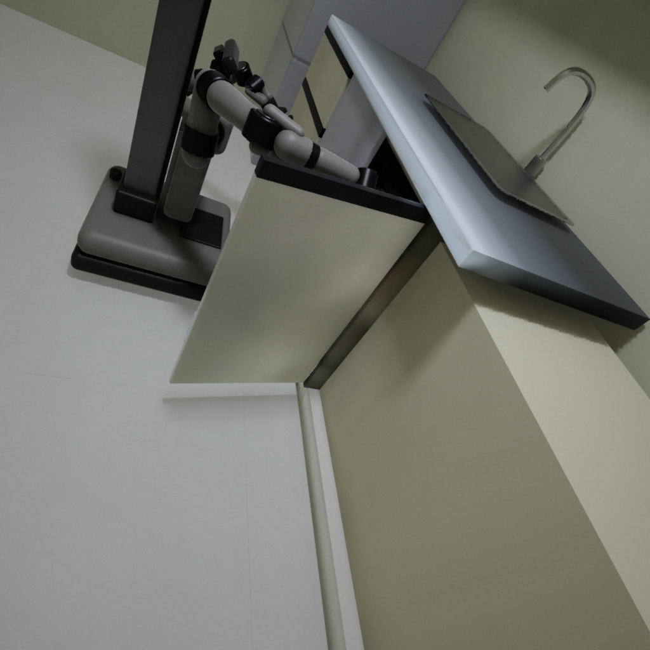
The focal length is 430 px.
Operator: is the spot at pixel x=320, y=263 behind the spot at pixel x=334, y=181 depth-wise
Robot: Yes.
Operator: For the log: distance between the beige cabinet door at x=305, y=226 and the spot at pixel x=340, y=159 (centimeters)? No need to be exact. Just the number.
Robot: 26
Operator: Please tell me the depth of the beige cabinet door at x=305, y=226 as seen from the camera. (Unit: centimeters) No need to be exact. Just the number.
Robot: 91
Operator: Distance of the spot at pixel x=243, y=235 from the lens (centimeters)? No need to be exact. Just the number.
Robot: 88
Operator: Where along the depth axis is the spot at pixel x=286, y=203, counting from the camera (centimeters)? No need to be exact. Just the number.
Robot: 85
